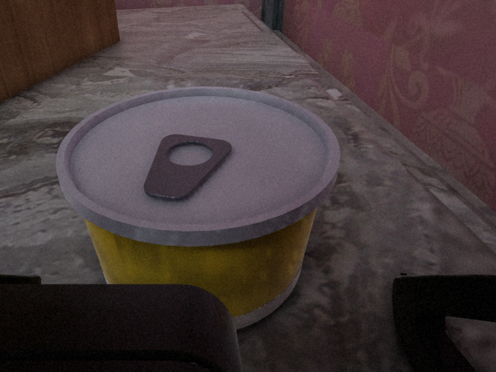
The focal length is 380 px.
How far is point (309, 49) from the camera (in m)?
0.45
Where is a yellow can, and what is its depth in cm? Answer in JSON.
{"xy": [237, 193], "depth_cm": 8.7}
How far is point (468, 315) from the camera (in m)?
0.07
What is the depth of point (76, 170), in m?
0.10
